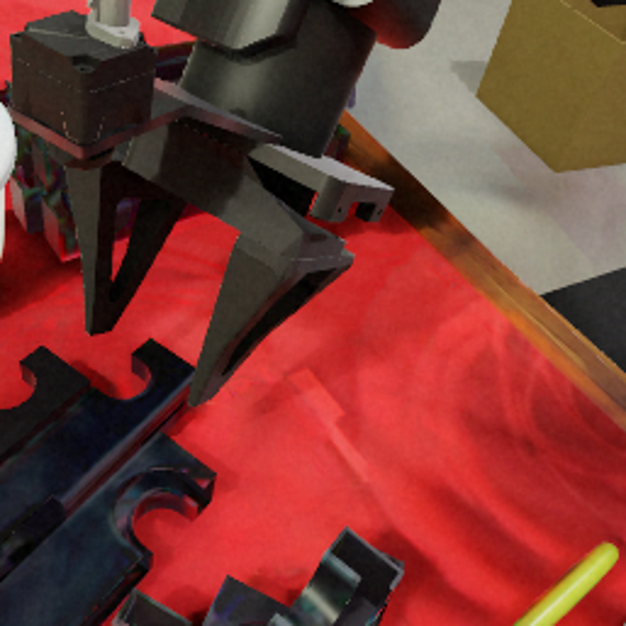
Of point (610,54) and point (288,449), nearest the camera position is point (288,449).
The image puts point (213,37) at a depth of 21 cm.
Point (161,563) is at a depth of 26 cm.
